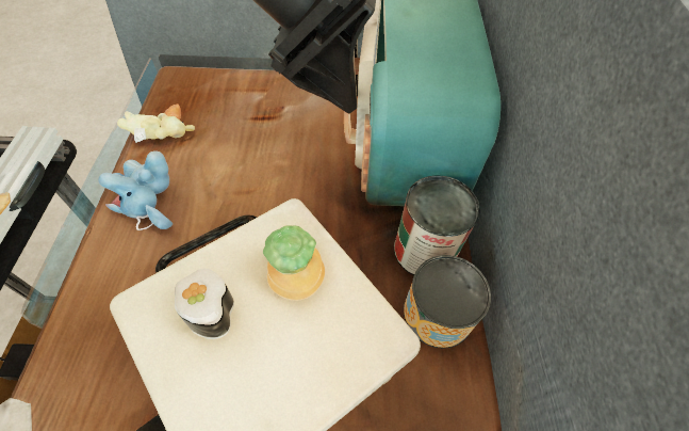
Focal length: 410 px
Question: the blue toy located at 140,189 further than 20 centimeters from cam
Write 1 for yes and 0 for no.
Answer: 1

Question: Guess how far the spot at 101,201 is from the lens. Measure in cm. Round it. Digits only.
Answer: 44

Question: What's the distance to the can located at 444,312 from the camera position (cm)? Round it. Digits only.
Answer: 32

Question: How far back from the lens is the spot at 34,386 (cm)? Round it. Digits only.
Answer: 33

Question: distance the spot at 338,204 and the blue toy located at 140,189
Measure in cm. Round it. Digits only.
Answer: 20

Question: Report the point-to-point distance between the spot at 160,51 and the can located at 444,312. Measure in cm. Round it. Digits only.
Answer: 53

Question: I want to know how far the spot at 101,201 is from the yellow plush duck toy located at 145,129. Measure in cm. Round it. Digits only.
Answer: 9

